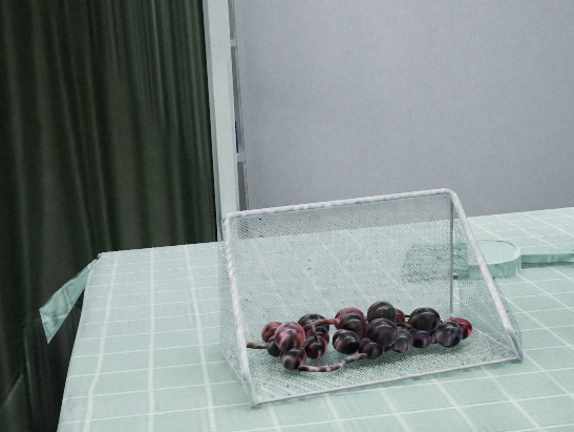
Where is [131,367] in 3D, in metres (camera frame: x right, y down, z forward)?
(-0.118, 0.115, 0.765)

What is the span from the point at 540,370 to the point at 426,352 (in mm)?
87

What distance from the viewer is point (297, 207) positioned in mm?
773

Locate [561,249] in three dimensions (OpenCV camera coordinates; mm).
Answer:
(276, 34, 1008)

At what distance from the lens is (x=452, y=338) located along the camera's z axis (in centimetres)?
73.5

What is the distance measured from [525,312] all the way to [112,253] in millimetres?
535

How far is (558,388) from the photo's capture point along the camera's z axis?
66.2 cm

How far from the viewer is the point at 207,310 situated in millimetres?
913

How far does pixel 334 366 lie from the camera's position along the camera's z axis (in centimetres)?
70.6

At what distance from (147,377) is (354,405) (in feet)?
0.550

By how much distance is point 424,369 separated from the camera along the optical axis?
71.7 cm

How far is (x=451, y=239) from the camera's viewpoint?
0.820 metres

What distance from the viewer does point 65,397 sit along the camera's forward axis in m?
0.710
